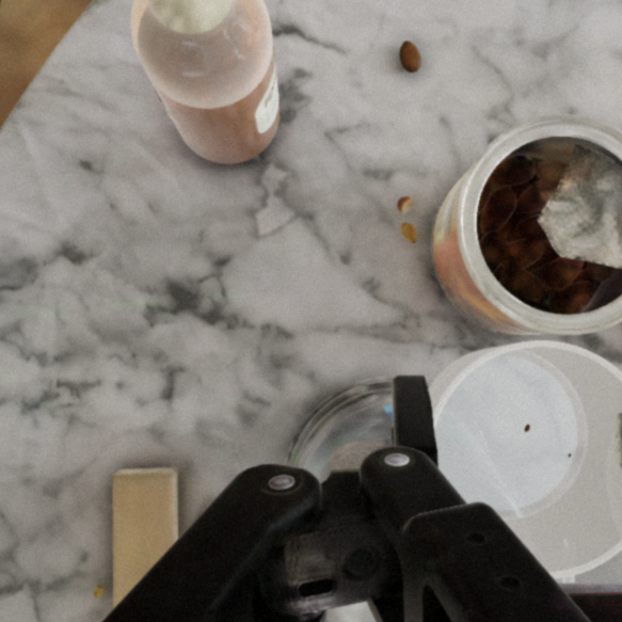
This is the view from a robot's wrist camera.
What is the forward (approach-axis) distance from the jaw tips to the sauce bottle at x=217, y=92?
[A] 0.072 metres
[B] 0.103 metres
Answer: [B]
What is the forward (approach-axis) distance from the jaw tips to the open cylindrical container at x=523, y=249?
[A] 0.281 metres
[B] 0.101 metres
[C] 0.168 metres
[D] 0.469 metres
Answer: [C]
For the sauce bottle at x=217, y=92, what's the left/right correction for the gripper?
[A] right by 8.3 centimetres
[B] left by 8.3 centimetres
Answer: [B]
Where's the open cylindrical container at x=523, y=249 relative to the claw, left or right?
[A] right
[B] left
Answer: [A]
